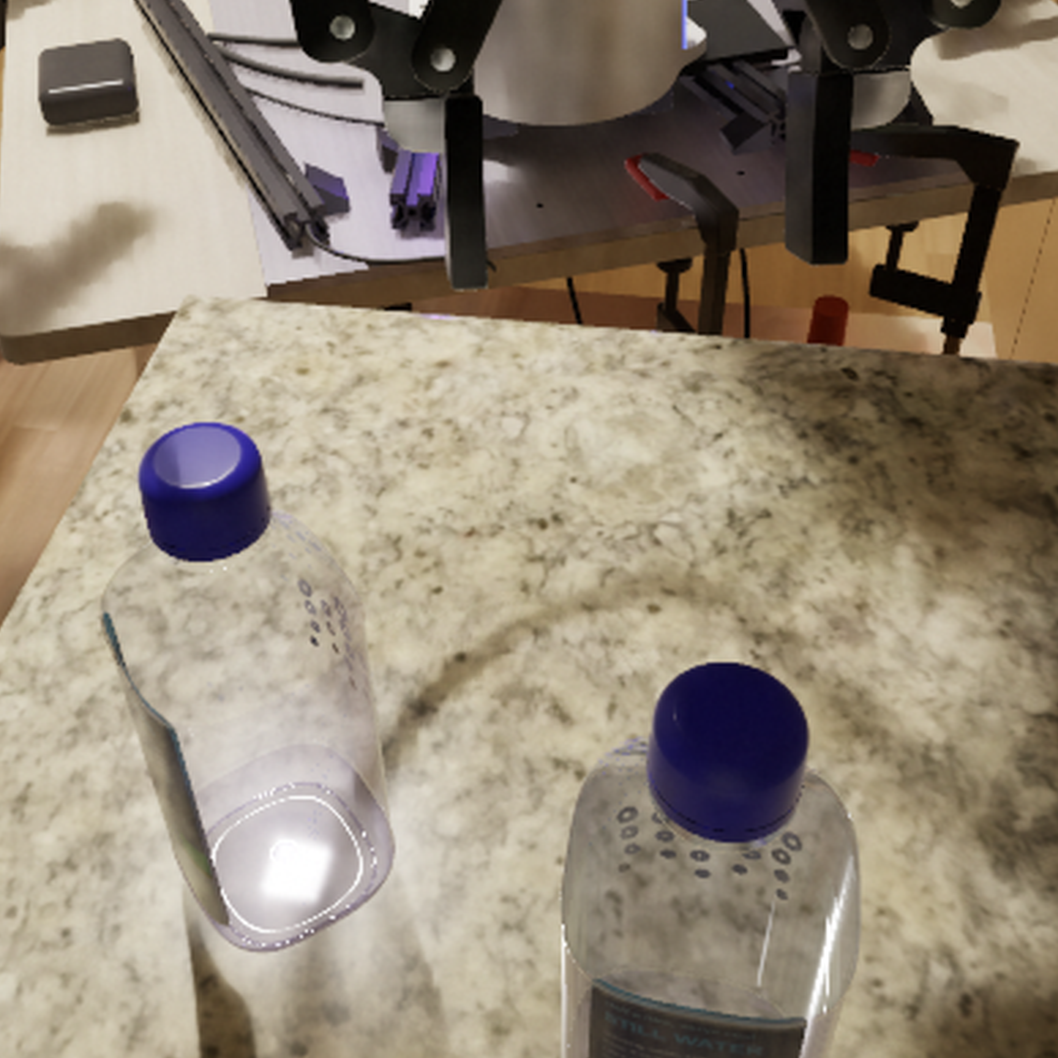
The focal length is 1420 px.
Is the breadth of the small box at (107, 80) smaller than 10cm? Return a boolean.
True

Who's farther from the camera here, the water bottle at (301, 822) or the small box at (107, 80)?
Between the water bottle at (301, 822) and the small box at (107, 80), the object deeper in the scene is the small box.

